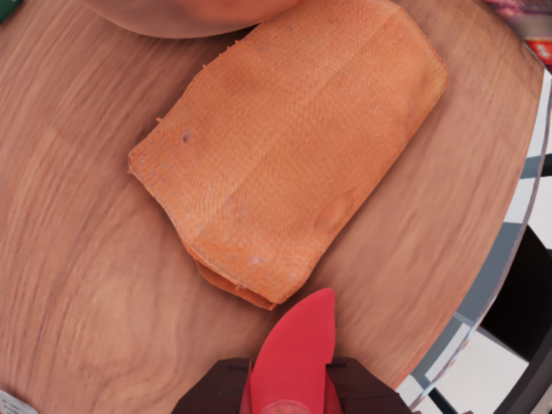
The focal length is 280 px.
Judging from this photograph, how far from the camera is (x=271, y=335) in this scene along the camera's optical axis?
0.256 feet

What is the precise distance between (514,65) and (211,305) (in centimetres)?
17.5

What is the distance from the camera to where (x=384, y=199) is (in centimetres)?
8.8

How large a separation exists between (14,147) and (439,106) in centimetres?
18.7

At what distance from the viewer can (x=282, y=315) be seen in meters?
0.09

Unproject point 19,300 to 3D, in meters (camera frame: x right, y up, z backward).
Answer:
(-0.125, -0.046, -0.088)

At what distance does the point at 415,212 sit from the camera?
3.48 inches

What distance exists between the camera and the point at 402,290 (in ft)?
0.29

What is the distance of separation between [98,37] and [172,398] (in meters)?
0.16

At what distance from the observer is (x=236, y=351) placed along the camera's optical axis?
0.09 meters

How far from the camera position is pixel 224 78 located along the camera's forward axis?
7.7 cm

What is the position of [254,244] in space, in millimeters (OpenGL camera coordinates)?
(-6, -10, -73)

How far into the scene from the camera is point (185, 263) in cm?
8.8

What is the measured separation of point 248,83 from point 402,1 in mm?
82
